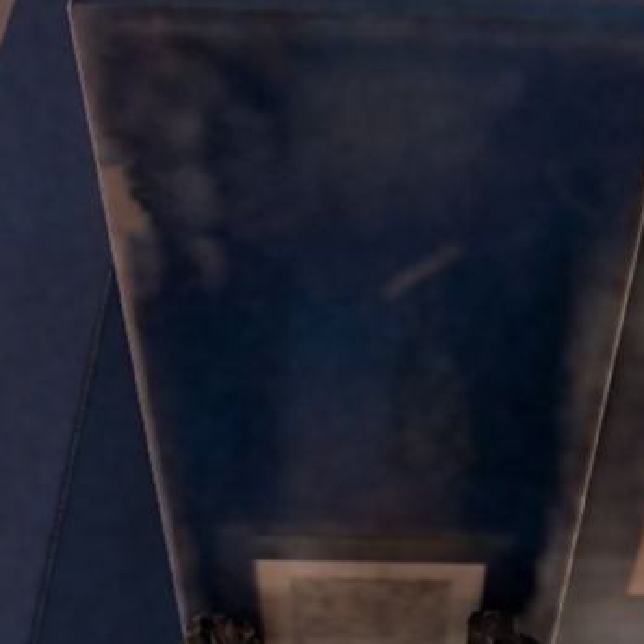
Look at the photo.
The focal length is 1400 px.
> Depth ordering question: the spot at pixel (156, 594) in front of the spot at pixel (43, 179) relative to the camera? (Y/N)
Y
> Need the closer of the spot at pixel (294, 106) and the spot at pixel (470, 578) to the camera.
The spot at pixel (294, 106) is the nearer one.
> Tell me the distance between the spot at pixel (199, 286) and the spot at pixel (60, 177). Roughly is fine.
roughly 6 inches
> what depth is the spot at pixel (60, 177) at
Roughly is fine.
It's 9 inches away.
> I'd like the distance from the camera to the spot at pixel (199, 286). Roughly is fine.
About 3 inches.
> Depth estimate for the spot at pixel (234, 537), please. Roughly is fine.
4 inches from the camera.
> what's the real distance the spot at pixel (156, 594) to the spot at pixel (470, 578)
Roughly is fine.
Around 3 inches, point to point.
